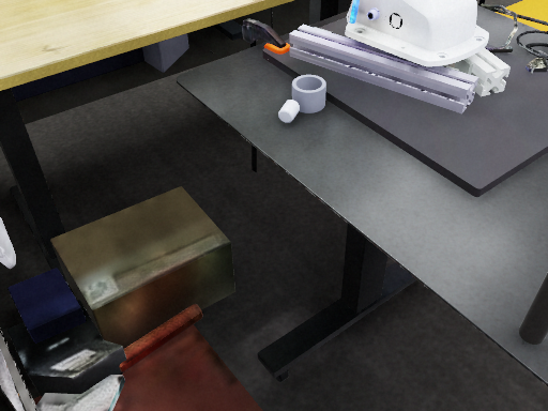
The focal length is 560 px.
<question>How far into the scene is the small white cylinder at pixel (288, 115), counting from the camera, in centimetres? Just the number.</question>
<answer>81</answer>
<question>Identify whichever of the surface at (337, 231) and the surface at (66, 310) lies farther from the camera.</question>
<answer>surface at (337, 231)</answer>
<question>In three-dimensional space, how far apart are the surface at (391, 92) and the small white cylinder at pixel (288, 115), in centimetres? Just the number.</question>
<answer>17</answer>
